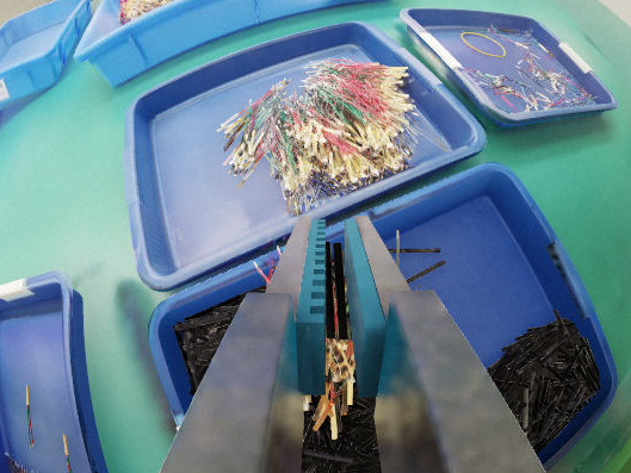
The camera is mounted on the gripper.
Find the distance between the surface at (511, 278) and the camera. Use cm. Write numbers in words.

fourteen centimetres

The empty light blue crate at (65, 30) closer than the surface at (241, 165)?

no

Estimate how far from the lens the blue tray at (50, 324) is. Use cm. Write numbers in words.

fifteen centimetres

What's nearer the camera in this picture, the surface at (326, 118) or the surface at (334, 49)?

the surface at (326, 118)

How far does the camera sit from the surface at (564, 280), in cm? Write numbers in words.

twelve centimetres

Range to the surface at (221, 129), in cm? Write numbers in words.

nineteen centimetres

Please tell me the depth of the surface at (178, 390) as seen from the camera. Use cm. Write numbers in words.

eleven centimetres

